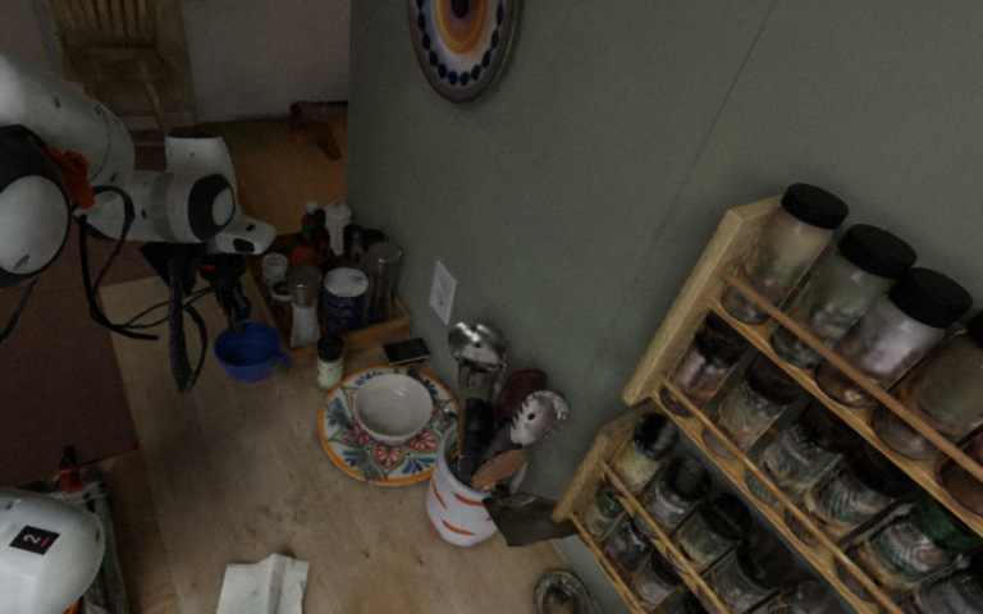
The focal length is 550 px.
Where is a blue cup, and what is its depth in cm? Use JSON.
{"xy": [260, 342], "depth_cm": 101.0}
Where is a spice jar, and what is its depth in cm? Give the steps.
Location: (594, 517)
Edges: (585, 500), (612, 528)
Size in the image = √((612 - 585)² + (528 - 500)²) = 39 px
True size ≈ 5.0 cm
Distance = focal length · true size / size in the image = 550 · 5.0 / 39 = 70.5 cm
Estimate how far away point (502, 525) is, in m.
0.719
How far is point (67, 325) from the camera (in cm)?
214.0
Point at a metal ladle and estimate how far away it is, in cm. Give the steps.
Location: (471, 339)
Edges: (470, 370), (504, 346)
Size in the image = √((504 - 470)² + (370 - 346)²) = 42 px
True size ≈ 6.2 cm
Distance = focal length · true size / size in the image = 550 · 6.2 / 42 = 81.2 cm
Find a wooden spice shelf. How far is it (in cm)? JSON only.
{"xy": [690, 301], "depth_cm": 46.4}
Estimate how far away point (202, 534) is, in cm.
83.2
